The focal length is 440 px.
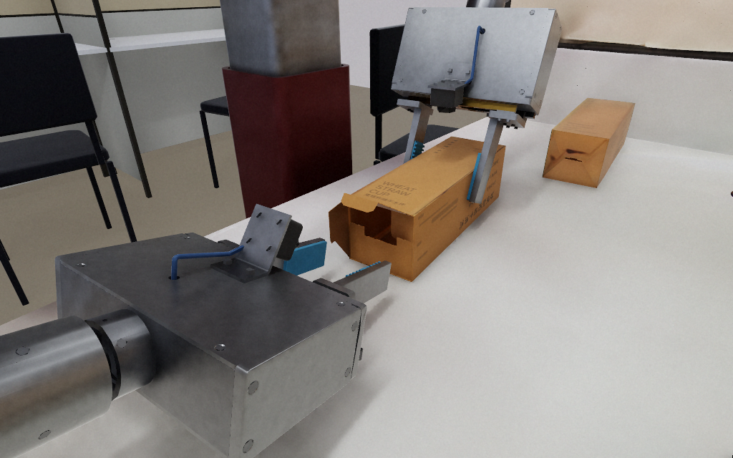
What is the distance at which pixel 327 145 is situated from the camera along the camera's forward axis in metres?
0.64

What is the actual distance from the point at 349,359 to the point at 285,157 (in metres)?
0.42

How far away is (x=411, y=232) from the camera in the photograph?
0.35 meters

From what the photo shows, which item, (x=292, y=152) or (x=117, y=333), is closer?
(x=117, y=333)

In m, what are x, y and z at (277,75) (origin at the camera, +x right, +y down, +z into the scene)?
(-0.114, -0.196, 0.559)

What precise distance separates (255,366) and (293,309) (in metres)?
0.05

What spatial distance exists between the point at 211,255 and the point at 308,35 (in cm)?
42.3

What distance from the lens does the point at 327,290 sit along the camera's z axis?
0.24 m

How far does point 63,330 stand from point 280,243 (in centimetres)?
10.8

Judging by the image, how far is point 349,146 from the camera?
2.233 ft

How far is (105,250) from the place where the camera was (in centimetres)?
24.4

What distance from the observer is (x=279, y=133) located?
0.58 m

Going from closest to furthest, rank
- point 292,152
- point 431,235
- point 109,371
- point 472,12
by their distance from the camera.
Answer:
point 109,371 < point 431,235 < point 472,12 < point 292,152

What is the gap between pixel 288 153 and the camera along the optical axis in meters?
0.60

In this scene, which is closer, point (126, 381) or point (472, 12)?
point (126, 381)

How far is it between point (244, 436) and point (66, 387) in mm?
66

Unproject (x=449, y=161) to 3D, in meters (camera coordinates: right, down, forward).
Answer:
(0.085, -0.069, 0.445)

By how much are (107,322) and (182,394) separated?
4.3 cm

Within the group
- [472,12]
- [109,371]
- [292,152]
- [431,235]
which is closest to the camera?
[109,371]

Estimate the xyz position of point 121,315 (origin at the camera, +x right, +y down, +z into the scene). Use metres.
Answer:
(-0.106, 0.038, 0.189)

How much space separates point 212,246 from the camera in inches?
10.82

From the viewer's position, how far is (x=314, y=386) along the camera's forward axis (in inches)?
7.95

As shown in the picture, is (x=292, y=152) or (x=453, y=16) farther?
(x=292, y=152)
